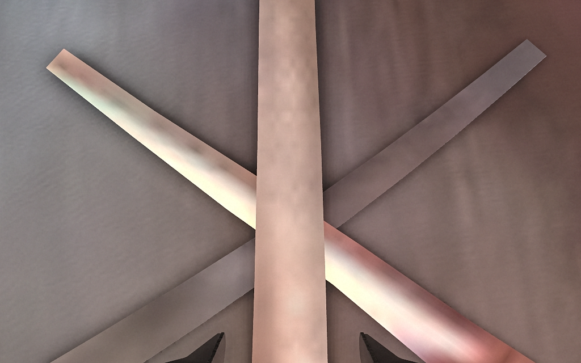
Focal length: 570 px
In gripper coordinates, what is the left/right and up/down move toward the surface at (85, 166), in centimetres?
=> 9 cm to the left, then 5 cm up
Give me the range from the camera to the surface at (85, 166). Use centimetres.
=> roughly 25 cm
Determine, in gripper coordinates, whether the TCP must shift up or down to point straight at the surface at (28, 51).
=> up
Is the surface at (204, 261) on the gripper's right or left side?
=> left
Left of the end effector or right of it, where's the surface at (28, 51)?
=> left
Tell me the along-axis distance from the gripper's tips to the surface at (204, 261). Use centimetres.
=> roughly 4 cm
